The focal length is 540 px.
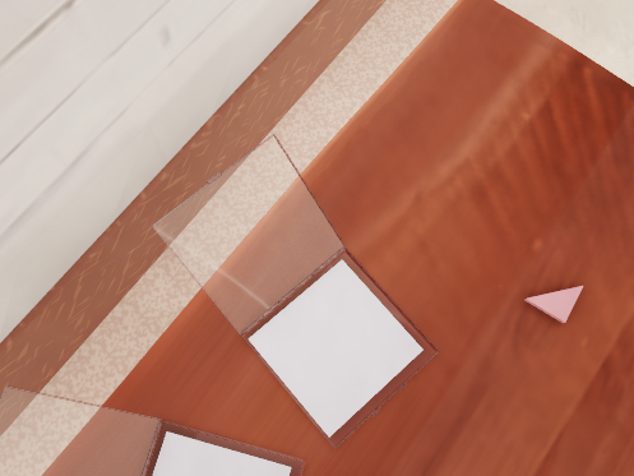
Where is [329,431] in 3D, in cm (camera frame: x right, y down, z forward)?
(1.0, 15.2, 41.7)

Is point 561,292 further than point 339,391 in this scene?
Yes

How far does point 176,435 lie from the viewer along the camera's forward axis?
40.8cm

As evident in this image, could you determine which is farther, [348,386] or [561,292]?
[561,292]

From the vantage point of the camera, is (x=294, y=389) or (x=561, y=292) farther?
(x=561, y=292)

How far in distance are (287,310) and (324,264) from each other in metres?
0.049

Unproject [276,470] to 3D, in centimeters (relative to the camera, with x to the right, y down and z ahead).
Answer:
(-3.1, 17.8, 40.6)

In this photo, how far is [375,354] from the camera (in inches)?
17.20

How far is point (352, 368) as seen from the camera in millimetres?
432

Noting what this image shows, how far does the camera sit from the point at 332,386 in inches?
16.83

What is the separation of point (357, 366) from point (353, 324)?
0.034 metres

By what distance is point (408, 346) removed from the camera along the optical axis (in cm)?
44.0

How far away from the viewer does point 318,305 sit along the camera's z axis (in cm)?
44.5

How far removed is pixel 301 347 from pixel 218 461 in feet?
0.350

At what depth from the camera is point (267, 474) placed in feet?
1.328

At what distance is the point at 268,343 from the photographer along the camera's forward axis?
434 mm
